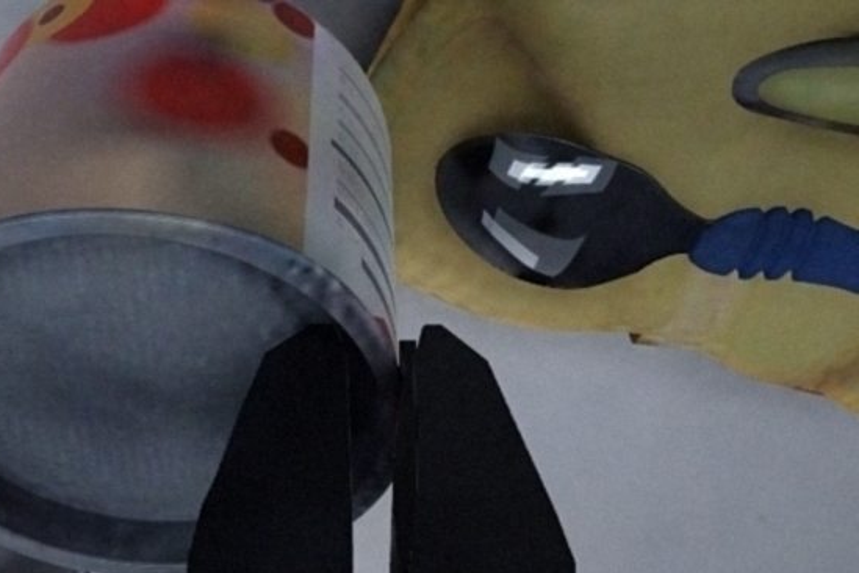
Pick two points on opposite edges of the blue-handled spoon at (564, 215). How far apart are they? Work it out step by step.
Actual size ≈ 7.1 cm
Edge pixels: (435, 178), (780, 278)
Size in pixels = √((780 − 435)² + (278 − 178)²) = 359 px
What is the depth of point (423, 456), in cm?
11.6
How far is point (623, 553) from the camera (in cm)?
32.6
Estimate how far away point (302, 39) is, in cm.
15.1
